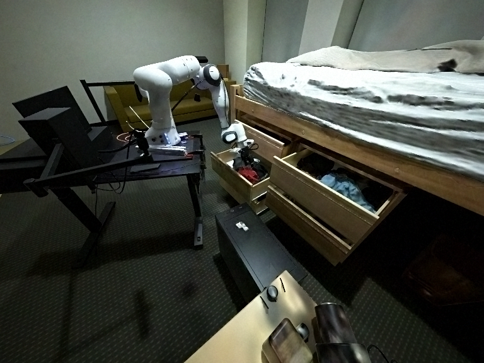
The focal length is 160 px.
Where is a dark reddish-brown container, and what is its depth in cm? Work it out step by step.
Location: (457, 265)
Opposite edges: (433, 305), (466, 244)
Size in the image = sqrt((466 - 433)^2 + (305 - 244)^2) = 69 px
Physical size ≈ 44.3 cm
Distance = focal length * physical size / size in the image = 160 * 44.3 / 69 = 102.7 cm
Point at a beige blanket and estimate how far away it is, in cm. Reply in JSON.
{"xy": [464, 58], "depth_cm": 104.4}
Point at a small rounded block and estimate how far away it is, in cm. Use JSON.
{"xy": [277, 348], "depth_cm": 28.1}
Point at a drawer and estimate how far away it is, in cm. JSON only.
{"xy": [341, 216], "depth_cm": 81.5}
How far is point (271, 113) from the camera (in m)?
1.192
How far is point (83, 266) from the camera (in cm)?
115.9
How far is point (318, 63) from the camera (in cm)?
116.0
